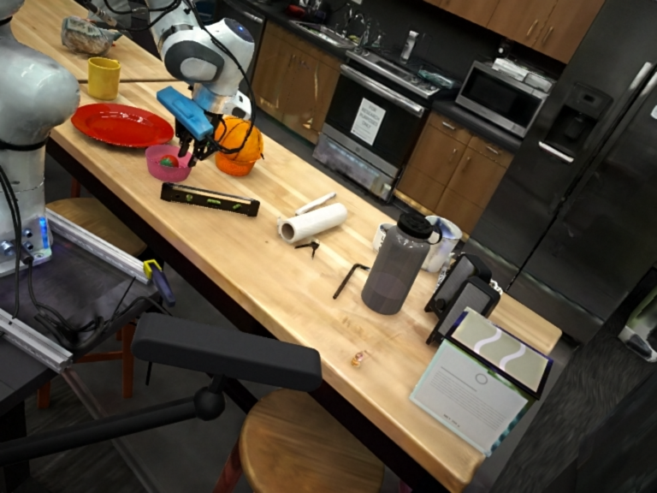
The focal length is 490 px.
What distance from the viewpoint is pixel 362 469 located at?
108.7 cm

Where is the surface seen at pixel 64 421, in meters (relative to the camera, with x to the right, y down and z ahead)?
(-0.878, 0.582, 1.632)

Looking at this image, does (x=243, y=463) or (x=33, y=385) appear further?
(x=243, y=463)

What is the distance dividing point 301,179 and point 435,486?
0.901 m

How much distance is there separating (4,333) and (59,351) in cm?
9.6

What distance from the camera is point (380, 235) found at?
1212 millimetres

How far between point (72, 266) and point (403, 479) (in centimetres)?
73.6

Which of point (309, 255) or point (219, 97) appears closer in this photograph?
point (219, 97)

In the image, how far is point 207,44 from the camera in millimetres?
931

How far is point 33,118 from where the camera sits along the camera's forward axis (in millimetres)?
757

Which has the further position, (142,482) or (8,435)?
(142,482)

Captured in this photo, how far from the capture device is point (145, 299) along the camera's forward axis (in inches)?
37.22

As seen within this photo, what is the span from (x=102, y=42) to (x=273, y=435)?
4.636 feet

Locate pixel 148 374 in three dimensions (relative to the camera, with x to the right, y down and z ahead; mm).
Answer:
(-392, 278, 1068)

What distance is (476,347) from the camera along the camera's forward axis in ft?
2.556

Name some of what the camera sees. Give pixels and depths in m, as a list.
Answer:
- box lid [480,329]: 0.822 m
- white box [482,398]: 0.779 m
- white paper roll [339,214]: 1.242 m
- red plate [93,122]: 1.325 m
- yellow cup [102,81]: 1.427 m
- dark grey water bottle [387,277]: 0.986 m

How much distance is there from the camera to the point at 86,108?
134.0 centimetres

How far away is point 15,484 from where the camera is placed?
4.397 feet
